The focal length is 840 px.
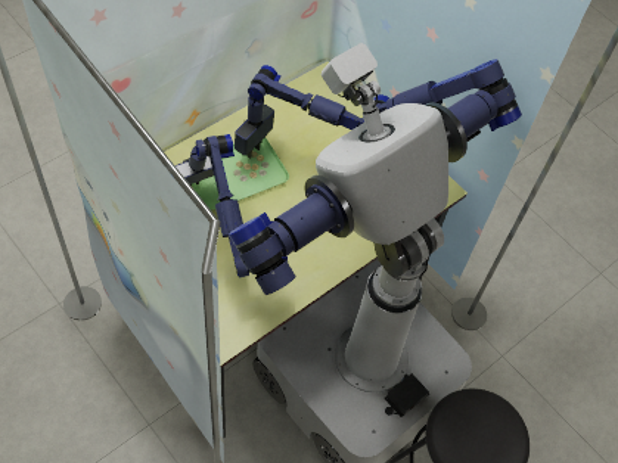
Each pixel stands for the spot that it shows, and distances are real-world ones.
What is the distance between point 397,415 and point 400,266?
2.566ft

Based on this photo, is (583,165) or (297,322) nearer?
(297,322)

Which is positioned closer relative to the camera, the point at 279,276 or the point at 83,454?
the point at 279,276

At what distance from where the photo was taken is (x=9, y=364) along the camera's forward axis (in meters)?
3.053

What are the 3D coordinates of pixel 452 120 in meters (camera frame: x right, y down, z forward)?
(0.356, -0.277, 2.083)

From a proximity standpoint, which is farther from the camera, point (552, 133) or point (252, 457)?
point (552, 133)

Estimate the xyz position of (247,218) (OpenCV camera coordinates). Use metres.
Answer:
(-0.190, -0.038, 2.581)

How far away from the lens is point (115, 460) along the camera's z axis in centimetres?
290.0

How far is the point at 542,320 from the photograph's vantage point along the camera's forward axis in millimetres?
3309

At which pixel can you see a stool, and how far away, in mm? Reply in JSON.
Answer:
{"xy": [459, 428], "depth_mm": 2563}

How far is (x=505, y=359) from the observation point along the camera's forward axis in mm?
3209

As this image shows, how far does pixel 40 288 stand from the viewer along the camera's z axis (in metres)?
3.223

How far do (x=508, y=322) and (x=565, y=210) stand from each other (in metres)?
0.633

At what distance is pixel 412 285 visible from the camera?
231.5cm

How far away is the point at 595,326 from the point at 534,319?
0.799 feet

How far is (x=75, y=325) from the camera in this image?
315.3 cm

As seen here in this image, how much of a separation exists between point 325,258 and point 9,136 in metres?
1.758

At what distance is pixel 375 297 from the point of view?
7.887 feet
